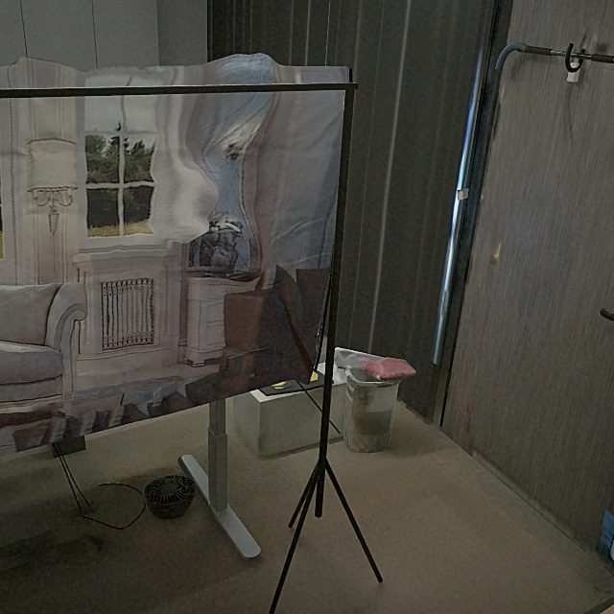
Compared with point x=432, y=183, is point x=554, y=284 closer to the camera? Yes or no?
Answer:
Yes.
Estimate how far the cylindrical container seen at x=369, y=418 lies from the floor fan seen at x=181, y=488 in the physical scene. No need to be exact.
Answer:
Roughly 0.9m.
Camera-to-cylindrical container seen at x=369, y=418 range? No need to be exact.
Answer:
Roughly 3.0m.
what is distance of the floor fan seen at x=181, y=488 to the camera
No need to be exact.
Answer:
Roughly 2.7m.
Distance of point x=534, y=65 from the lens? No need to be exact.
Answer:
Roughly 2.4m.
